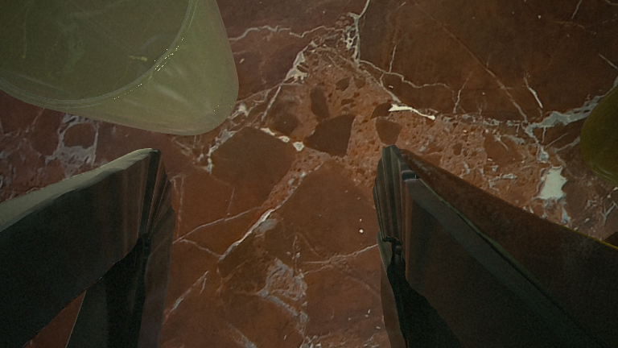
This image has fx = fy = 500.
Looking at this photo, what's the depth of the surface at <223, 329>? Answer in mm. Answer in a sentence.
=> The surface at <223, 329> lies at roughly 291 mm from the camera.
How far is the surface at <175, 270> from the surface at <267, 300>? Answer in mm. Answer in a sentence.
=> The segment joining the surface at <175, 270> and the surface at <267, 300> has a length of 57 mm.
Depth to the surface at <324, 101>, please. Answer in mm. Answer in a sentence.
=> The depth of the surface at <324, 101> is 299 mm.
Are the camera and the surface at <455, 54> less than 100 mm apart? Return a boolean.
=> false
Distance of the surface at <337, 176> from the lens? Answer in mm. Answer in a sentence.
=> The camera is separated from the surface at <337, 176> by 295 mm.
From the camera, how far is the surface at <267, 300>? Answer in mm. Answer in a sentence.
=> In this image, the depth of the surface at <267, 300> is roughly 291 mm.
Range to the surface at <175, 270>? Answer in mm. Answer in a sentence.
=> The image puts the surface at <175, 270> at a depth of 295 mm.
